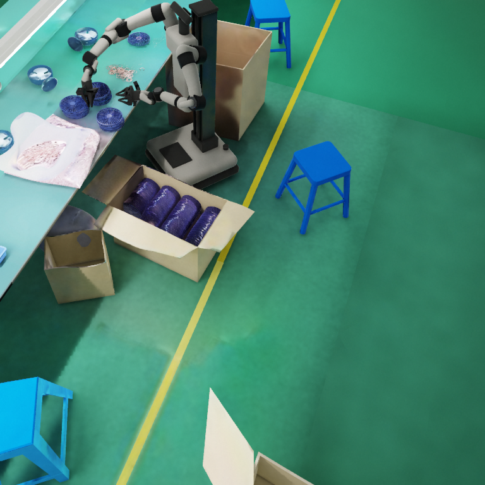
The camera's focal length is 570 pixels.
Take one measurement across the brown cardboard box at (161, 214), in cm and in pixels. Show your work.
Real span ≈ 53.2 cm
Edge pixels: (142, 256), (178, 179)
Span in pixels = sqrt((178 - 142)^2 + (256 - 179)^2) = 85 px
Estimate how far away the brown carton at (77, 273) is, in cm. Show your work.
Real span ≈ 40.5 cm
Edge pixels: (70, 232), (82, 299)
Span in pixels = sqrt((82 - 70)^2 + (299 - 232)^2) = 68 px
Distance = focal length * real span / span in pixels = 570 * 40.5 / 68 = 339.5 cm
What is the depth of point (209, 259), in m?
3.549
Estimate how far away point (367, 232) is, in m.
3.785
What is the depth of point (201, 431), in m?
2.959
